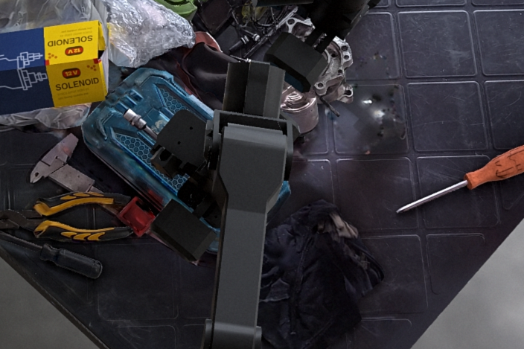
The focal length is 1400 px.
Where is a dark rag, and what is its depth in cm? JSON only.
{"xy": [312, 300], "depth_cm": 166.3}
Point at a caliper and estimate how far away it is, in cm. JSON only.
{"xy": [62, 171], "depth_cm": 171.0}
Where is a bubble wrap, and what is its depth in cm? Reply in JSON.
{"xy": [141, 42], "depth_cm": 170.3}
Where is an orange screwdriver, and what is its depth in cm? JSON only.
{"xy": [510, 164], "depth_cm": 173.0}
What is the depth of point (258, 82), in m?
1.354
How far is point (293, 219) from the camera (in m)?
1.708
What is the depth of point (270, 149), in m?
1.285
